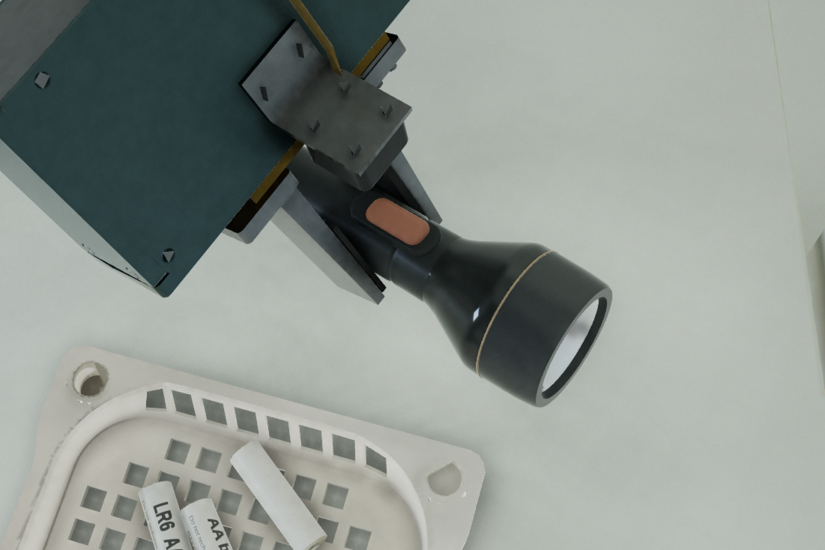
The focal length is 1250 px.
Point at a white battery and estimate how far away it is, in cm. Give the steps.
Location: (272, 497)
Opposite edges: (241, 447), (315, 549)
Apparent size = √((315 − 241)² + (549 − 447)²) = 126 px
Real size ≈ 5.1 cm
Depth = focal length × real size / apparent size = 1250 × 5.1 / 126 = 50.6 cm
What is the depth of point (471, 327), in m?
0.414
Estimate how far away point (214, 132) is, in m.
0.373
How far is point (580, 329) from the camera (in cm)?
44.1
